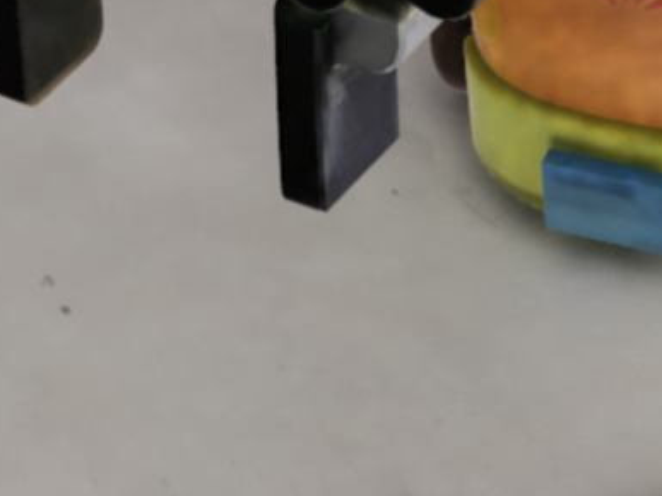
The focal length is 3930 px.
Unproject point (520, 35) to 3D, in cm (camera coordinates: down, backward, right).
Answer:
(-3.9, -71.3, 3.4)

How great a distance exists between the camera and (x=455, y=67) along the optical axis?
74.9cm

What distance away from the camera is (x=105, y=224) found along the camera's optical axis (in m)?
0.74

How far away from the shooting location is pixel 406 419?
0.69 meters

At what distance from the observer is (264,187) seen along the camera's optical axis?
0.75 metres

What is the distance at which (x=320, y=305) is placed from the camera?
0.72 metres

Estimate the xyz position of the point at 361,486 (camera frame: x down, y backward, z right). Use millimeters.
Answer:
(41, -680, 5)

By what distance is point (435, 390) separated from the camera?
0.70 meters

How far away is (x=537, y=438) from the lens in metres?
0.69

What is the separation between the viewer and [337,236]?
733mm

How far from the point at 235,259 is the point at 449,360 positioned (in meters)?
0.05

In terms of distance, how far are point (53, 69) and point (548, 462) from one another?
0.14m

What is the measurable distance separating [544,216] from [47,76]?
0.17 m

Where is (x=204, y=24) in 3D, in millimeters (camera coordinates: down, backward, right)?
(-45, -788, -25)

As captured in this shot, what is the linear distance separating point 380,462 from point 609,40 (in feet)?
0.29

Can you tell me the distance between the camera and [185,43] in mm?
784
